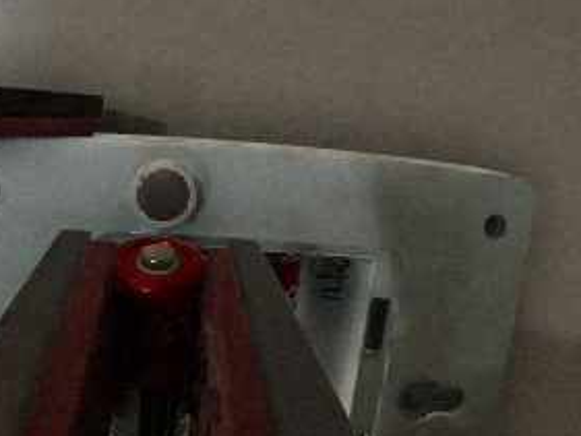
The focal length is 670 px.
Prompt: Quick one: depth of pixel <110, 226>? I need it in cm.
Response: 10.0 centimeters

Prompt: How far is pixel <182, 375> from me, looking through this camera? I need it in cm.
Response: 7.1 centimeters

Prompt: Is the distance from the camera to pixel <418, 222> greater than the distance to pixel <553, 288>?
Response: no

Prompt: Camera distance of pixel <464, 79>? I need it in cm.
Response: 13.6 centimeters

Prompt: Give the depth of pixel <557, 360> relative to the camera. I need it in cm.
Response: 15.2 centimeters

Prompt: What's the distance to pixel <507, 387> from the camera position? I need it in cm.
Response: 15.0 centimeters

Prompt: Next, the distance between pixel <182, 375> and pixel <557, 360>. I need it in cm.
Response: 11.3 centimeters

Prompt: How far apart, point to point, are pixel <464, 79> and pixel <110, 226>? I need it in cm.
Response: 8.0 centimeters

